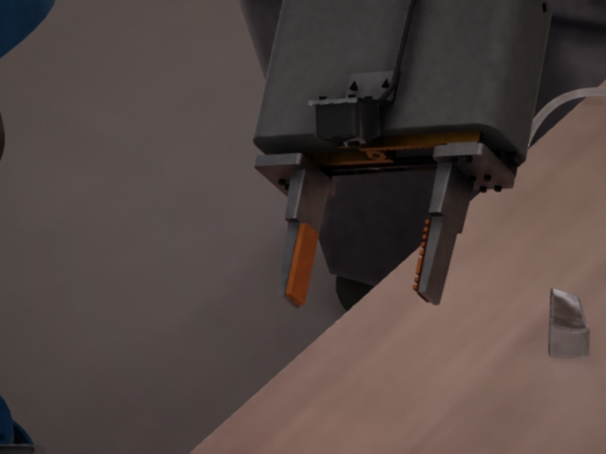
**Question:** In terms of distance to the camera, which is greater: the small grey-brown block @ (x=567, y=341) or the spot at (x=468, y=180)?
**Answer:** The small grey-brown block @ (x=567, y=341).

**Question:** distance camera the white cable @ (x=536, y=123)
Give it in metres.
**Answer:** 1.99 m.

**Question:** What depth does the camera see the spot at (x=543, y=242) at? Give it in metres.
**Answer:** 1.85 m.

